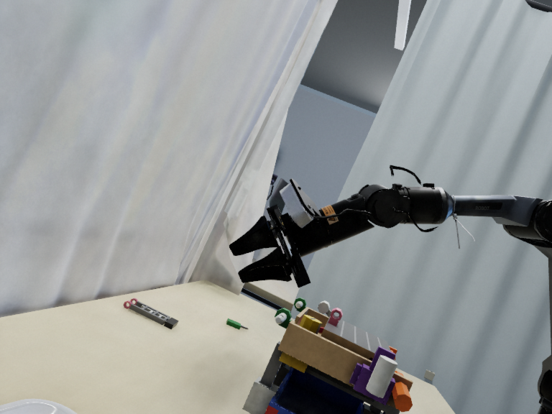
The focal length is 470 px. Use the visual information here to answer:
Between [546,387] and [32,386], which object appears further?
[546,387]

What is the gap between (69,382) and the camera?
18.00 inches

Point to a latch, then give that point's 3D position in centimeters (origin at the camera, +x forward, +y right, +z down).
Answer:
[377, 380], at (38.6, 8.3, 14.2)

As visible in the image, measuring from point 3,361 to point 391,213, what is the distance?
50.8cm

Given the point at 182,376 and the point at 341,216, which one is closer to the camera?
the point at 182,376

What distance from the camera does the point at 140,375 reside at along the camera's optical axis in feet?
1.78

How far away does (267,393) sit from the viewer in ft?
1.55

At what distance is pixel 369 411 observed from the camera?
1.798ft

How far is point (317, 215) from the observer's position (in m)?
0.67

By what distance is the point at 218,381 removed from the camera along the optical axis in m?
0.63

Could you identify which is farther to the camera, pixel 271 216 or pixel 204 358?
pixel 271 216

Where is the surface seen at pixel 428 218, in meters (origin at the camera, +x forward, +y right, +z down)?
(0.703, 0.227, 0.017)

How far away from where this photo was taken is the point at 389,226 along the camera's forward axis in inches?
27.40

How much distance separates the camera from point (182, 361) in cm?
64.3

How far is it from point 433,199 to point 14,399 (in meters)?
0.57

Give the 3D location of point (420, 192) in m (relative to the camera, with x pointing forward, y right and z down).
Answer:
(0.702, 0.215, -0.022)

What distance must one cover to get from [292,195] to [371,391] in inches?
12.73

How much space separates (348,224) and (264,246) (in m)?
0.14
